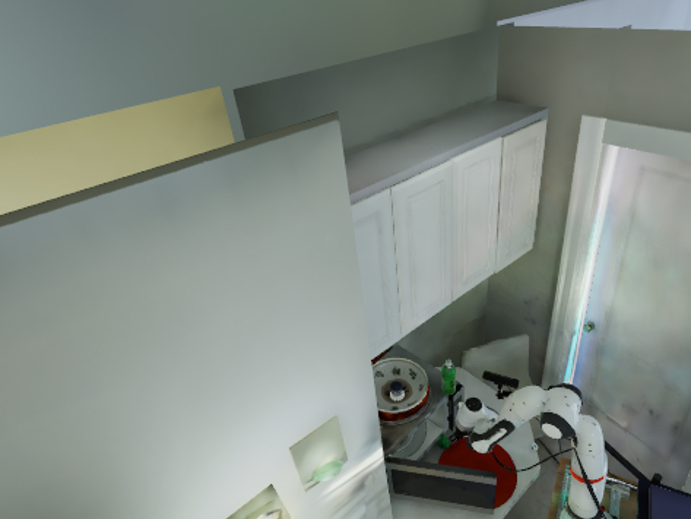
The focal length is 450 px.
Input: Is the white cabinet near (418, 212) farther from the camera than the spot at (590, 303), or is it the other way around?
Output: spot at (590, 303)
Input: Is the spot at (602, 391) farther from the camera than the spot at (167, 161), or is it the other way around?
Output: spot at (602, 391)
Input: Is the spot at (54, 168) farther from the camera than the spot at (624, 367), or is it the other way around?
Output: spot at (624, 367)
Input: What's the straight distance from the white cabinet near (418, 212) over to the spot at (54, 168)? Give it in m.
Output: 1.2
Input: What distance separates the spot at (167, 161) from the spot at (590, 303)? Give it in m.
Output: 2.4
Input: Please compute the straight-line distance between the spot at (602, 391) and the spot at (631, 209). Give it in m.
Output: 1.3
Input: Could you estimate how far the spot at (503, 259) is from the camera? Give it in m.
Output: 2.3
